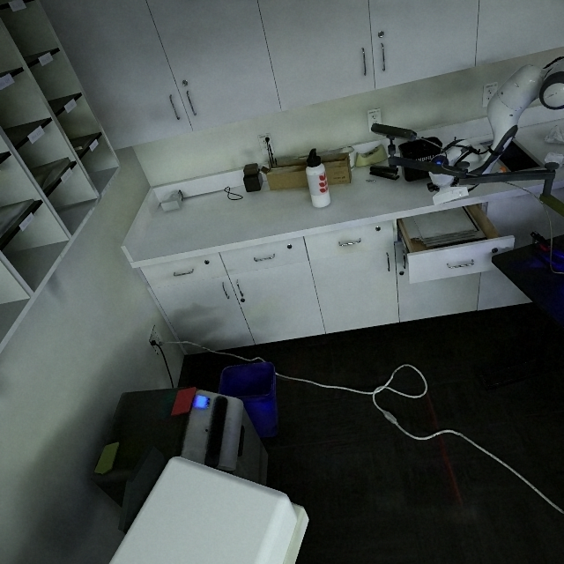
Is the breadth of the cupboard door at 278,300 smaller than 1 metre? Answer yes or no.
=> yes
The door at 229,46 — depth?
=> approximately 1.78 metres
